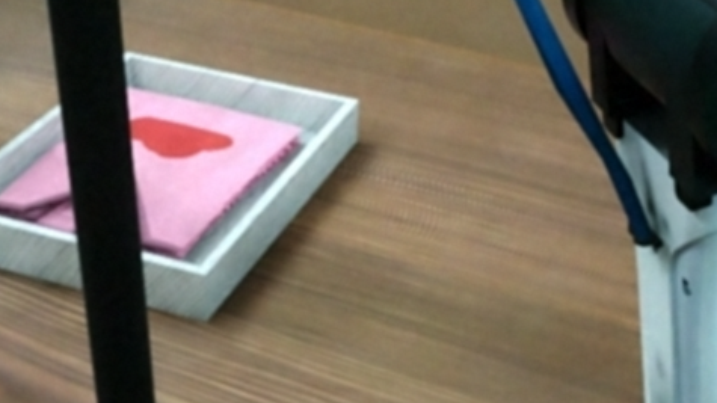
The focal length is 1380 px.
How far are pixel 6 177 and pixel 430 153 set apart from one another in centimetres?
35.1

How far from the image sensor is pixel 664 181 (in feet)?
1.40

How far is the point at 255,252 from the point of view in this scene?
1.02m

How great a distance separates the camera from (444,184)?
113.5 cm

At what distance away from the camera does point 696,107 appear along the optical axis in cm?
37.7

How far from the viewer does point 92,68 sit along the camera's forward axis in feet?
1.59

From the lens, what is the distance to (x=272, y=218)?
1.04m

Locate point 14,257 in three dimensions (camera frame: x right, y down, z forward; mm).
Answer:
(-246, 40, 992)

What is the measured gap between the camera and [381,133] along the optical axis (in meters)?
1.21

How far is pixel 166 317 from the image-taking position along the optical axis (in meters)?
0.96

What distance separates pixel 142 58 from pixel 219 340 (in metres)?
0.38

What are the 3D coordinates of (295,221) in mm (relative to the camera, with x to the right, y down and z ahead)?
(-49, 15, 1076)

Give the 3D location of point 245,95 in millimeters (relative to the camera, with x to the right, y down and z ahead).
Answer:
(-98, -91, 1203)

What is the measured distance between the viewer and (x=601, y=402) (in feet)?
2.94
